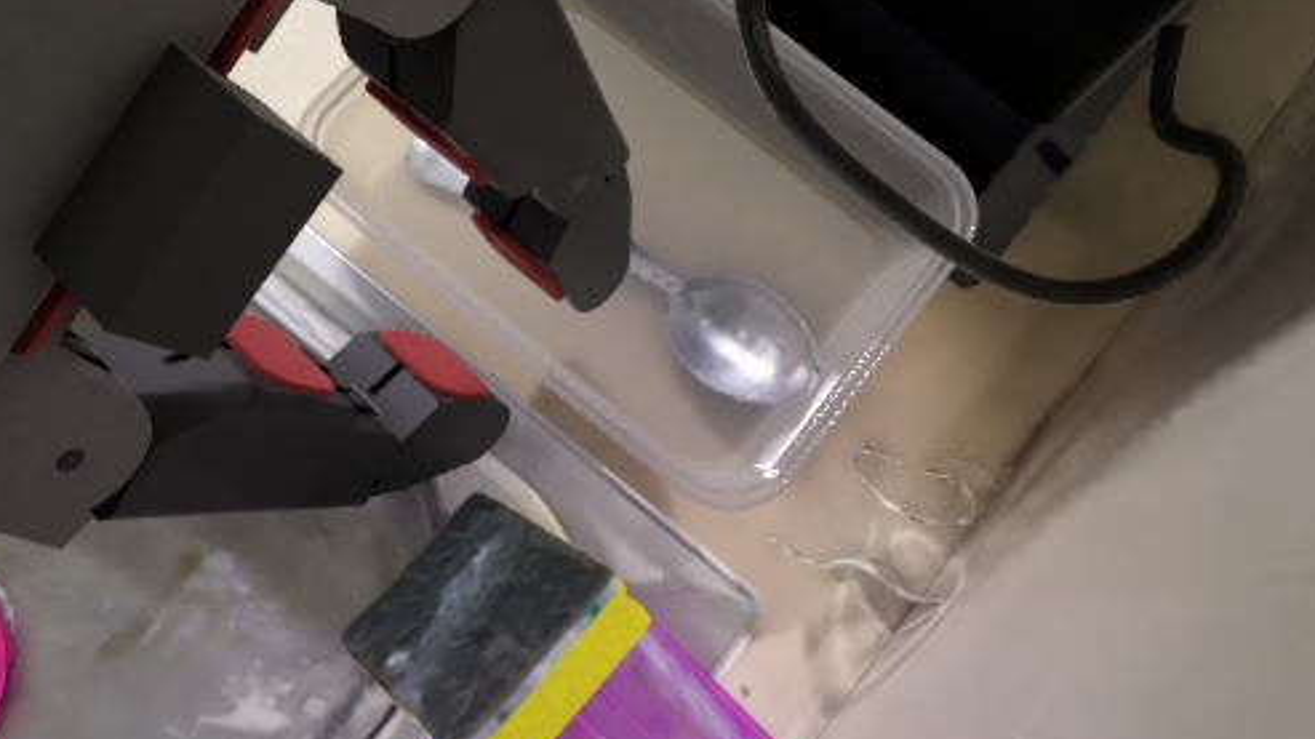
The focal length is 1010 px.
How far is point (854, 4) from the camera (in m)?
0.408
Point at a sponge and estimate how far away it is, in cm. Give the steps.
Pixel: (505, 622)
Endpoints: (413, 722), (578, 547)
Apparent size = sqrt((578 - 413)**2 + (722 - 547)**2) = 241 px
Real size ~ 6.8 cm
Distance from the camera = focal length * real size / apparent size = 1010 * 6.8 / 241 = 28.5 cm
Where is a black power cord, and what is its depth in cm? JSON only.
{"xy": [1166, 132], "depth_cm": 36.2}
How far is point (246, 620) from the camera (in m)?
0.503
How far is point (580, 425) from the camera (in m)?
0.371
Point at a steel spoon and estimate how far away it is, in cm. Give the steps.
Pixel: (740, 356)
Endpoints: (707, 383), (728, 274)
Apparent size = sqrt((728 - 707)**2 + (383 - 274)**2) = 111 px
Real size ~ 4.3 cm
Distance from the camera = focal length * real size / apparent size = 1010 * 4.3 / 111 = 39.1 cm
